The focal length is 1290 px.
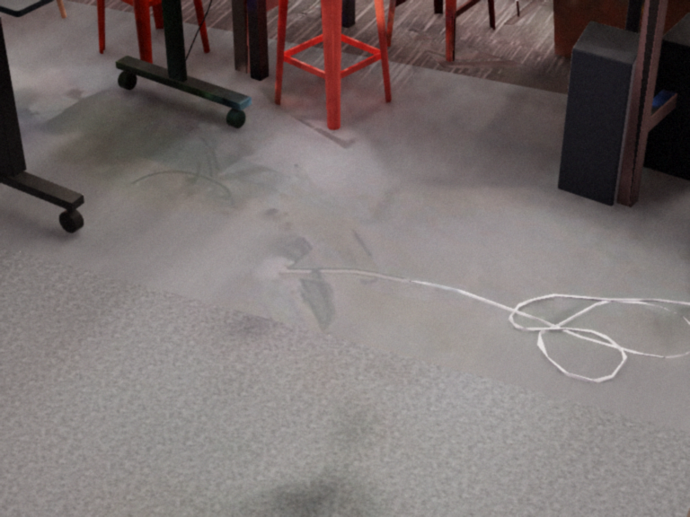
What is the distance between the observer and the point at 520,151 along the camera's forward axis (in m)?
4.193

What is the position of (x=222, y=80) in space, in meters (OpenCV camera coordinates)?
(-0.441, -0.641, 4.625)

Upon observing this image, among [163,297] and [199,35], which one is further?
[199,35]

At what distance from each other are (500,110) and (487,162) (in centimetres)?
35.2

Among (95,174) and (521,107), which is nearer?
(95,174)

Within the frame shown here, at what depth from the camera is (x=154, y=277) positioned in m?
3.647

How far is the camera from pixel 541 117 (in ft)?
14.358

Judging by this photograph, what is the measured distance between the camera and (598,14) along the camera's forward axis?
4.510 metres

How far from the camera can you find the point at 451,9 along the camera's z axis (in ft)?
15.147

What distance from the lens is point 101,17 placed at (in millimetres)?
4717

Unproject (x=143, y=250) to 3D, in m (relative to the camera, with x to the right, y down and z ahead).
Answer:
(-0.589, -0.022, 3.757)

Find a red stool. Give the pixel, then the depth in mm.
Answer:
(331,40), 4158 mm

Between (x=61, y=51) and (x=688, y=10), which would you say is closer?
(x=688, y=10)

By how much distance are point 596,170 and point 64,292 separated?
1.609m

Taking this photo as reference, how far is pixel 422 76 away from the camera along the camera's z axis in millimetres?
4629

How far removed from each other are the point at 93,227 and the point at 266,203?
52.7cm

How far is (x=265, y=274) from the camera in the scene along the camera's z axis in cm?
365.5

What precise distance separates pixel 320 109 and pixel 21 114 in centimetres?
103.2
